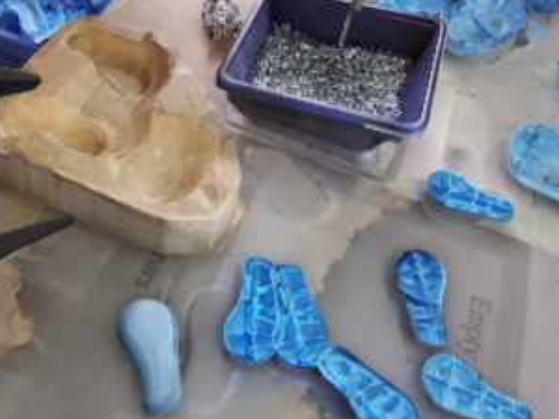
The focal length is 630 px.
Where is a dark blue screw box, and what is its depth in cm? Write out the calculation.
Location: (362, 131)
Endpoints: (225, 55), (433, 99)
Size in pixels = √((433 − 225)² + (99 − 55)²) = 213 px
Physical size ≈ 16.5 cm
Depth = focal length × physical size ÷ size in pixels = 630 × 16.5 ÷ 213 = 48.8 cm
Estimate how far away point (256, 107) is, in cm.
49.7
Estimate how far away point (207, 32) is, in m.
0.583
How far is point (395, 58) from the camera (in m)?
0.568
